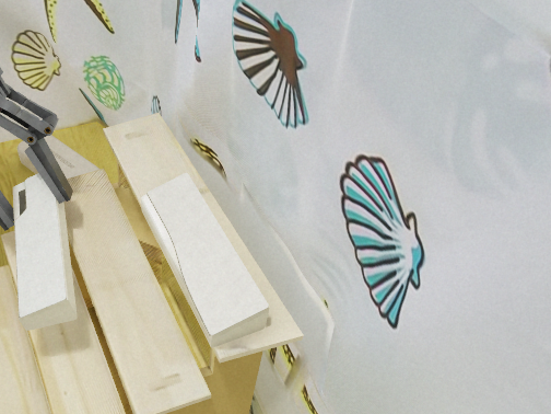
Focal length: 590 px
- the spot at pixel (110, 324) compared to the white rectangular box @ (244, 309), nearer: the white rectangular box @ (244, 309)
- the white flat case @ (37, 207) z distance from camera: 0.526 meters
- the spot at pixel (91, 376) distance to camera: 0.555 meters
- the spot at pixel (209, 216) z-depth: 0.515 meters
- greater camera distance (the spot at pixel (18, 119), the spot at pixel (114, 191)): the spot at pixel (114, 191)
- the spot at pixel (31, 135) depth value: 0.489 meters
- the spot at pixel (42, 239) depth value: 0.503 meters
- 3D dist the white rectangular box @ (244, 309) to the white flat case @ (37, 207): 0.225 meters
